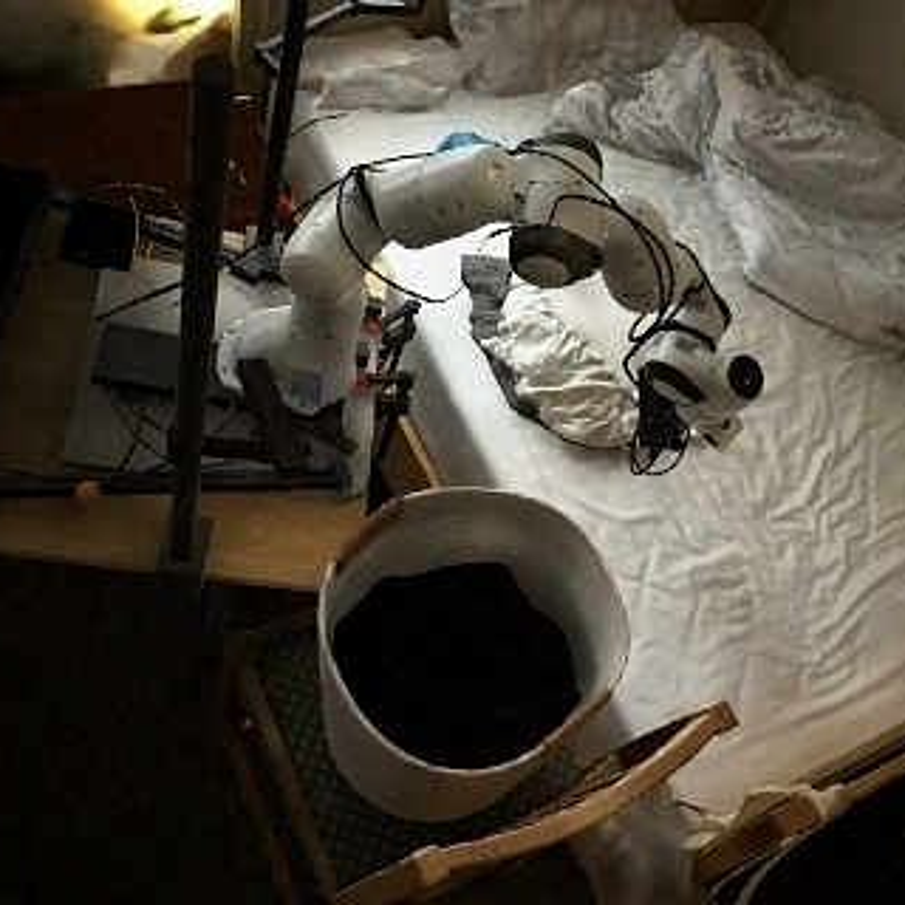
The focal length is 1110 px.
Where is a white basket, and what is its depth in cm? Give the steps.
Position in the image: (459, 516)
Opposite edges: (331, 748), (582, 529)
Size in pixels = √((582 - 331)² + (748 - 529)²) = 333 px
Real size ≈ 46.7 cm
Distance = focal length × real size / size in pixels = 1110 × 46.7 / 333 = 155.7 cm
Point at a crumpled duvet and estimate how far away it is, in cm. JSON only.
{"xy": [883, 202], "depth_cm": 253.5}
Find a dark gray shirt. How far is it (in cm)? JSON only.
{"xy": [496, 287], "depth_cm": 221.1}
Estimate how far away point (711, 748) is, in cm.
186.2
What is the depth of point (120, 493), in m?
1.662
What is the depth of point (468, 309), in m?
2.203
